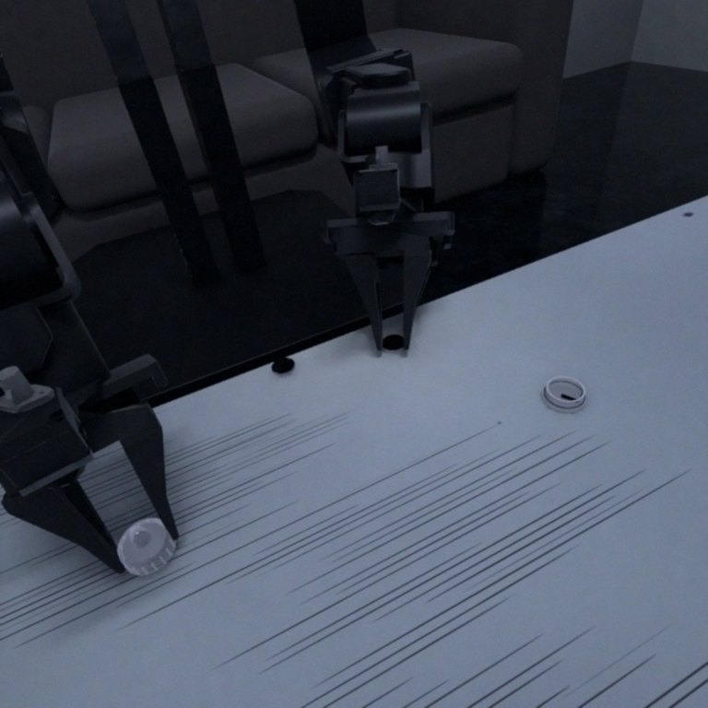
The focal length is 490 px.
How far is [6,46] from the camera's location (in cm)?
146.6

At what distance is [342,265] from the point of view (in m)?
0.934

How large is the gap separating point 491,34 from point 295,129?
2.526ft

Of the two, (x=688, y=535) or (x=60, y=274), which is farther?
(x=60, y=274)

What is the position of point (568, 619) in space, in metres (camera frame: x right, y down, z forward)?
(0.105, 0.131, 0.239)

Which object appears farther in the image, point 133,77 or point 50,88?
point 50,88

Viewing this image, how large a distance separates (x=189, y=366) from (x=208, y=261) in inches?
9.77

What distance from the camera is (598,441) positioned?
0.315 m

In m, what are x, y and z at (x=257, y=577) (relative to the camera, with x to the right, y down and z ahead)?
(-0.054, 0.125, 0.273)

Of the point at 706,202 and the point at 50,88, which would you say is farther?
the point at 50,88

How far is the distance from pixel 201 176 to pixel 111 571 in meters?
1.122

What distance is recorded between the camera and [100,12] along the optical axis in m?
0.652

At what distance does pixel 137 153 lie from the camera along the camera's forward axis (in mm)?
1129

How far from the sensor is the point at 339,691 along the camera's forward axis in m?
0.227

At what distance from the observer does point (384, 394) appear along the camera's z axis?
0.370m

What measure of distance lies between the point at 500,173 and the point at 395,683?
1.677 m

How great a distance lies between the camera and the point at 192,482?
0.328 m
